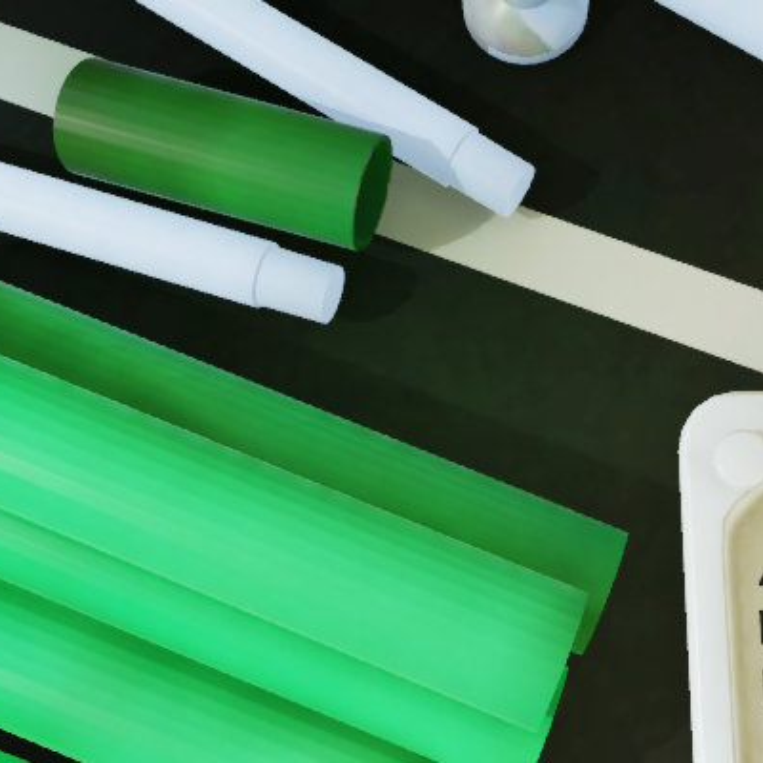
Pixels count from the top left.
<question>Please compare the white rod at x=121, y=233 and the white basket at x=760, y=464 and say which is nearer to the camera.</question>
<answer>white basket</answer>
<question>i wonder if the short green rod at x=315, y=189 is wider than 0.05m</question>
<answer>no</answer>
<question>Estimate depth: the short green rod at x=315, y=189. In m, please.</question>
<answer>0.242</answer>
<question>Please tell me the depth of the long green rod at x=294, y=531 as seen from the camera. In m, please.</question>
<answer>0.201</answer>
